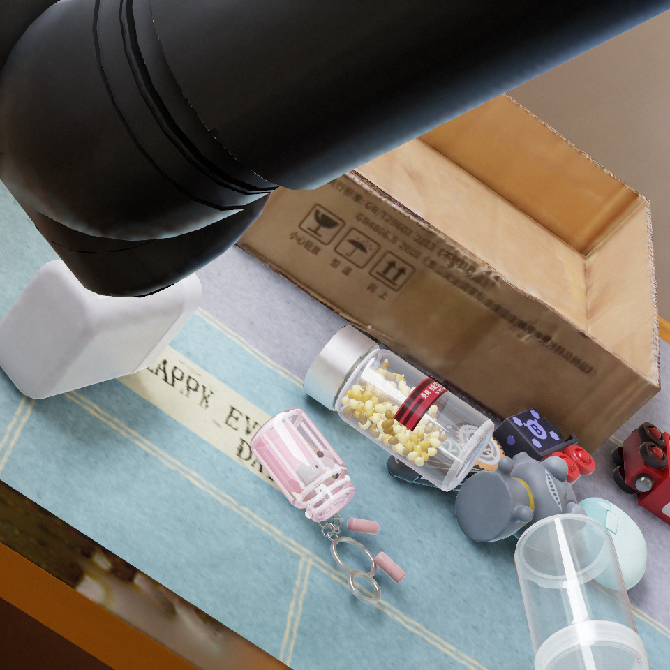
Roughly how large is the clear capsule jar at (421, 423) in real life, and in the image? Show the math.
Actual span ≈ 8.0 cm
Opposite edges: (351, 374), (476, 462)
Span in the image = √((476 − 351)² + (462 − 374)²) = 153 px
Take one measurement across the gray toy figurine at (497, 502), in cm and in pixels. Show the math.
Actual span ≈ 6.4 cm
Opposite edges: (456, 517), (566, 478)
Span in the image = √((566 − 456)² + (517 − 478)²) = 117 px
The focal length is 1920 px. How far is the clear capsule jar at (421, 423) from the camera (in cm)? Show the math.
Distance from the camera = focal length × actual span ÷ span in the image = 1920 × 8.0 ÷ 153 = 100.4 cm
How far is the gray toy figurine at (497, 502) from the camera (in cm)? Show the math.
Distance from the camera = focal length × actual span ÷ span in the image = 1920 × 6.4 ÷ 117 = 105.0 cm
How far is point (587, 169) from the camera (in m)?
1.269
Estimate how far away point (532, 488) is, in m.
0.992
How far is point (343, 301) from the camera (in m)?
1.066
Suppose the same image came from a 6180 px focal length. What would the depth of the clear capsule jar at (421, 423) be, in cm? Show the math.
Distance from the camera = focal length × actual span ÷ span in the image = 6180 × 8.0 ÷ 153 = 323.1 cm
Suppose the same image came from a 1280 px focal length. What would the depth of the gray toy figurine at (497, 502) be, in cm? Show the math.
Distance from the camera = focal length × actual span ÷ span in the image = 1280 × 6.4 ÷ 117 = 70.0 cm
